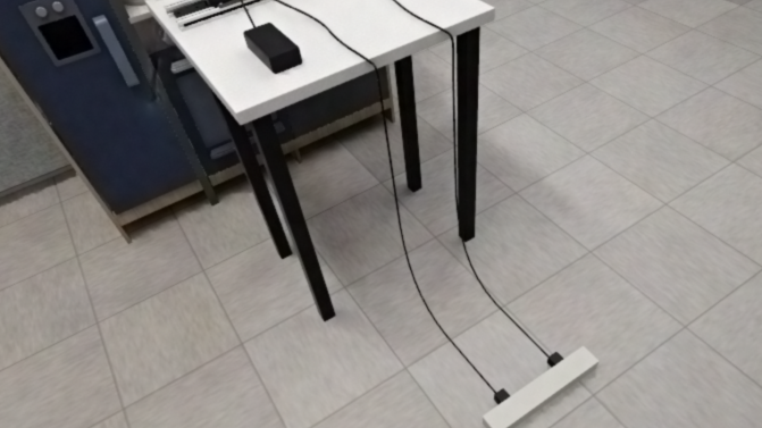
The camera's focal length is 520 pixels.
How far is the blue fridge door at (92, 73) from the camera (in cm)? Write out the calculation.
Actual size ≈ 25.6 cm
Edges: (36, 102), (135, 52)
Size in the image = √((135 − 36)² + (102 − 52)²) = 111 px
Depth = focal length × actual size / size in the image = 520 × 25.6 / 111 = 119.9 cm
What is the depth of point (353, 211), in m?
1.62
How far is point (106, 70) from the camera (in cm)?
129.0
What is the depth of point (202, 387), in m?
1.27
